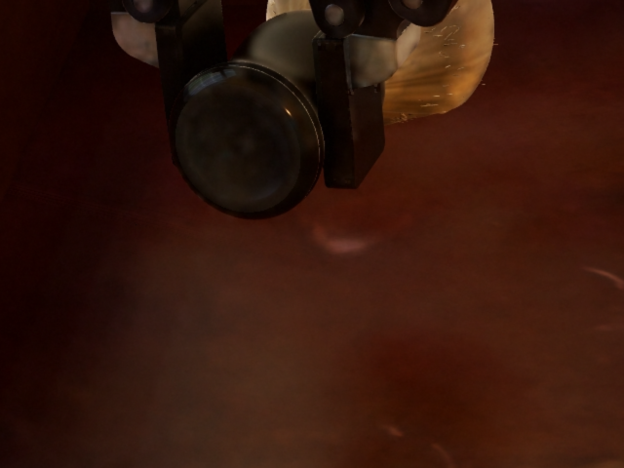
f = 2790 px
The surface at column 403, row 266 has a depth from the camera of 71 cm.
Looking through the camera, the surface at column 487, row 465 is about 64 cm away.
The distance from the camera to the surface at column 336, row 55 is 61 cm.
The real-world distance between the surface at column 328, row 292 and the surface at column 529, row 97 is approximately 11 cm.
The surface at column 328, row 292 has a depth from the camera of 71 cm.
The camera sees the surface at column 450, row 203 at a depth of 74 cm.
